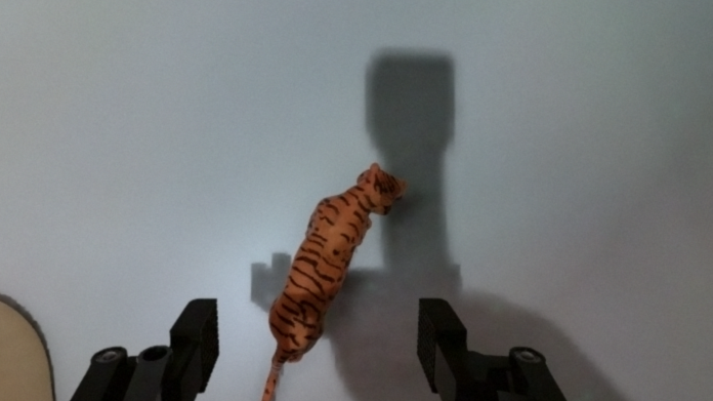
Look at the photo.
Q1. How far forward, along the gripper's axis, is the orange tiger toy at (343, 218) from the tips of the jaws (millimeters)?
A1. around 52 millimeters

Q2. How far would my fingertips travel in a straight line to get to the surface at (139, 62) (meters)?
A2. around 0.20 meters

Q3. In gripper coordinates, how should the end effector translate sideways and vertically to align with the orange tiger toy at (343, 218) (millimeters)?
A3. right: 10 millimeters and up: 20 millimeters

